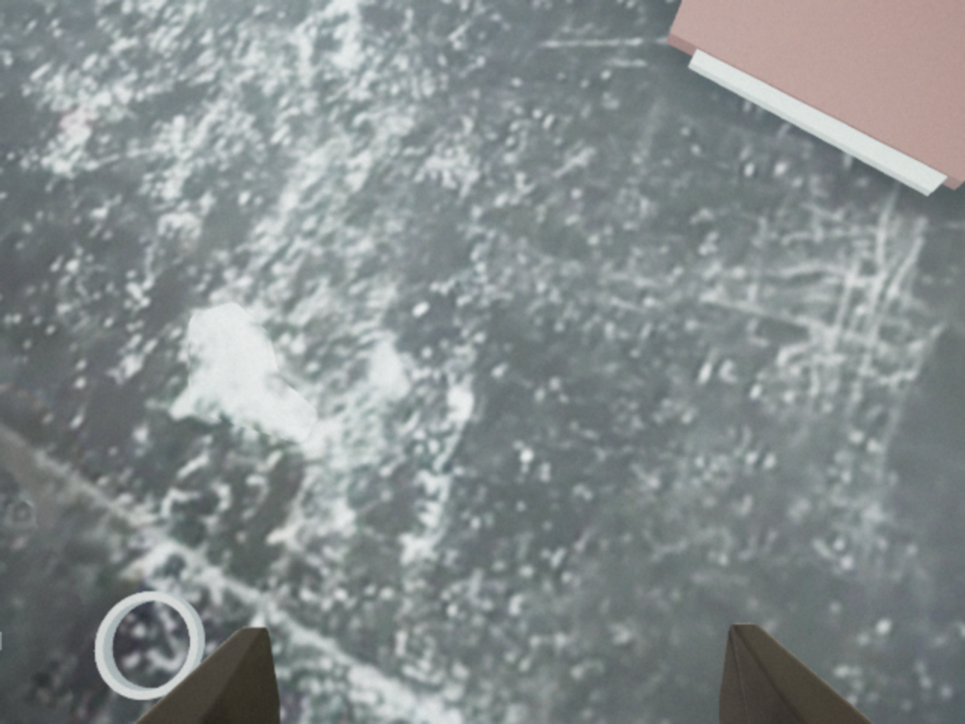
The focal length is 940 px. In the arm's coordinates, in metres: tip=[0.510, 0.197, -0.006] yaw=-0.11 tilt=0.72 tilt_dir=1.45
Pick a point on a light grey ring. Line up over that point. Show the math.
Light grey ring: at (106, 670)
Spot straight below the gripper: (495, 641)
Gap right in the image ≈ -0.069 m
Gap up in the image ≈ -0.005 m
Image right, in the arm's axes = (cos(yaw), sin(yaw)) = (cos(-0.11), sin(-0.11)) = (0.994, -0.110)
Image up, in the arm's axes = (-sin(yaw), cos(yaw)) = (0.110, 0.994)
Move = gap right · image right + gap up · image up = -0.069 · (0.994, -0.110) + (-0.005) · (0.110, 0.994) = (-0.069, 0.003) m
New position = tip + move = (0.510, 0.197) + (-0.069, 0.003) = (0.441, 0.200) m
Distance to move = √((-0.069)² + 0.003²) = 0.069 m
Lined up before the move (within 0.02 m)? 0.069 ≥ 0.02, so no
